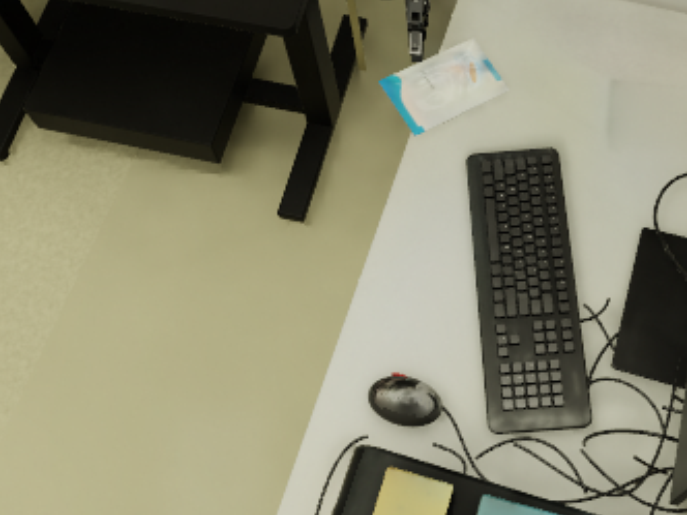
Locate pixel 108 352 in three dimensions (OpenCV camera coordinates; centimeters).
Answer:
(-55.1, 22.6, 233.4)

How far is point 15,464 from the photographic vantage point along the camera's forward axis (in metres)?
2.248

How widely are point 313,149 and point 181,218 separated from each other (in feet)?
1.227

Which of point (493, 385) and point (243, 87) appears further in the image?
point (243, 87)

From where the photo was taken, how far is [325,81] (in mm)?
2308

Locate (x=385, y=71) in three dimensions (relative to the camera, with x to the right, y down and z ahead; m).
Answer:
(0.115, -0.500, 2.578)

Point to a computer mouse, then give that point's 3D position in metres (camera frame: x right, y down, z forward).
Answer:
[383, 396], at (0.061, 0.206, 1.422)

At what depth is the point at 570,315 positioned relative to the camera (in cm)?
146.1

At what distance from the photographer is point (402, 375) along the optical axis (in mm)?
1445

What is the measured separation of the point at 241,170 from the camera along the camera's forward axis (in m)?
2.500

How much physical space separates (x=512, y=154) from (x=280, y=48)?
3.974 ft

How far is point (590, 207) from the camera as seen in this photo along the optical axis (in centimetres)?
154.9

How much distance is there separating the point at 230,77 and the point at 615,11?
102.0cm

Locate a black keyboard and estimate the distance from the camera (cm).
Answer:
(518,311), 147.7 cm

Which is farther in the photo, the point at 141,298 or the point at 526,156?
the point at 141,298

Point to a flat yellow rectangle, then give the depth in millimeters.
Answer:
(421, 513), 890 millimeters

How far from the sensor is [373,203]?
2418 millimetres

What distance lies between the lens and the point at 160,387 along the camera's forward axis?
7.487 feet

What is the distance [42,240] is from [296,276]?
0.649 metres

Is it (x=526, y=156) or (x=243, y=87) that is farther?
(x=243, y=87)
